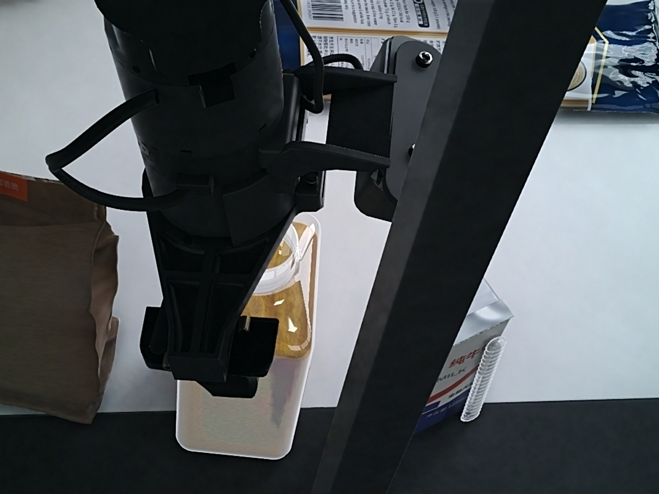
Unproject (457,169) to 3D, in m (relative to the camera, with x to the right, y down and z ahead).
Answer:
(0.026, -0.016, 0.244)

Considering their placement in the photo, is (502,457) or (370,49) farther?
(370,49)

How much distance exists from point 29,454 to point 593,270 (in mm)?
343

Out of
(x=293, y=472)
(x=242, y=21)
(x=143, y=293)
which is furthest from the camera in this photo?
(x=143, y=293)

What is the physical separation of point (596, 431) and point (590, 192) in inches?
6.44

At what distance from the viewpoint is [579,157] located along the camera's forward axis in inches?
30.10

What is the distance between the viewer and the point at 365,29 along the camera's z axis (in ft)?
2.524

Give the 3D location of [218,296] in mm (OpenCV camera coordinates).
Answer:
(-42, 19, 455)

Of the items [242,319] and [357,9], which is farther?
[357,9]

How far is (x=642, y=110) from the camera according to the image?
779 millimetres

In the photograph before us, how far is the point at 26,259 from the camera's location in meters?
0.534

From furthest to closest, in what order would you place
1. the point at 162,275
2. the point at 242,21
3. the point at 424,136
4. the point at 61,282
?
the point at 61,282 > the point at 162,275 > the point at 242,21 > the point at 424,136

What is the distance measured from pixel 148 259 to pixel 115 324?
0.049 metres

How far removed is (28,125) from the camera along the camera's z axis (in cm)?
72.7

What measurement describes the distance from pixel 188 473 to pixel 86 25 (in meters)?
0.314

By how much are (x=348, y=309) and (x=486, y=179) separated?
1.445 feet

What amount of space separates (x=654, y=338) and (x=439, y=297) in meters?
0.442

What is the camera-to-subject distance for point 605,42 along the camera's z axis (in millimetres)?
789

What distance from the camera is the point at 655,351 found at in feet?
2.280

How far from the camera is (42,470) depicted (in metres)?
0.613

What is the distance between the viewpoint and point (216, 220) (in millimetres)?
455

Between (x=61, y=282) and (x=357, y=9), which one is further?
(x=357, y=9)

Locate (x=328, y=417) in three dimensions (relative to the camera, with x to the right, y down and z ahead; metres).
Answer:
(-0.001, 0.092, 0.647)
